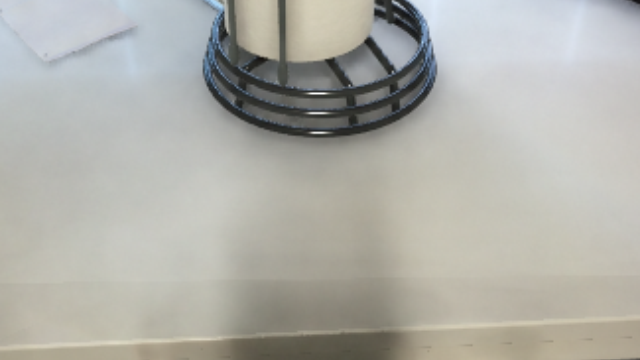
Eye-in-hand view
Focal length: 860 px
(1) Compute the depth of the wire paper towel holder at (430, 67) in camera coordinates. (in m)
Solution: Depth: 0.606 meters.
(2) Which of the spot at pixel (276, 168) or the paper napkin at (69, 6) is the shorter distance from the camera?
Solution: It looks like the spot at pixel (276, 168) is nearer.
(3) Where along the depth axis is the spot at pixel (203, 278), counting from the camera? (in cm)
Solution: 48.1 centimeters or so.
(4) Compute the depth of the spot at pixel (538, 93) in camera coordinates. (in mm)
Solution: Roughly 613 millimeters from the viewpoint.
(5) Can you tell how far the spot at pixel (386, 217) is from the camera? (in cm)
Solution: It's about 51.9 centimeters away.
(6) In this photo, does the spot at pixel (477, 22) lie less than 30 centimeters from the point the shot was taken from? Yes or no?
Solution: no
